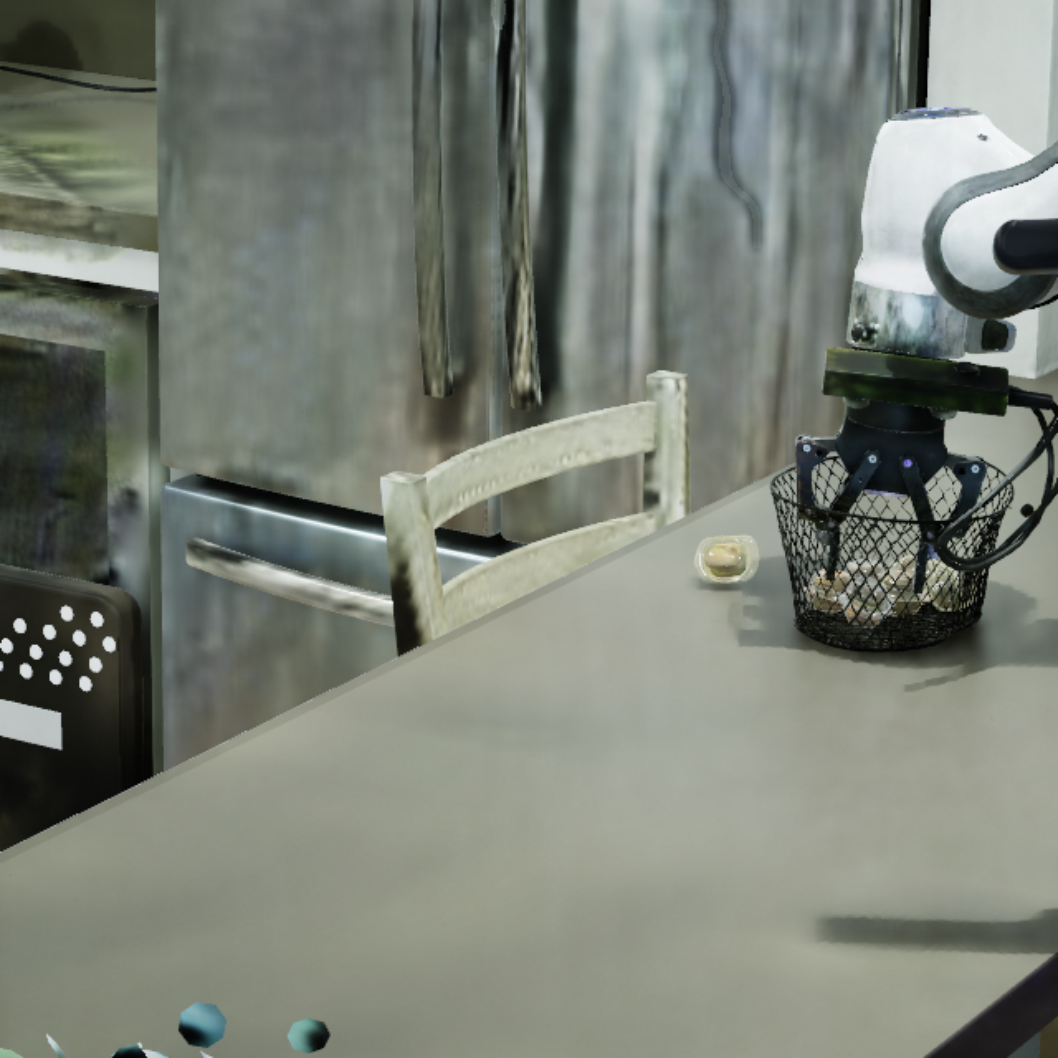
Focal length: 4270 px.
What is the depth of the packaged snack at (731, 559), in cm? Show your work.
Physical span ≈ 4.9 cm
Edges: (694, 559), (758, 559)
Apparent span = 758 - 694 = 64 px
Distance from the camera = focal length * physical span / apparent span = 4270 * 4.9 / 64 = 326.9 cm
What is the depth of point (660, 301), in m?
4.032
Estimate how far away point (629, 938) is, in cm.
258.1
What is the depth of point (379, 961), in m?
2.542
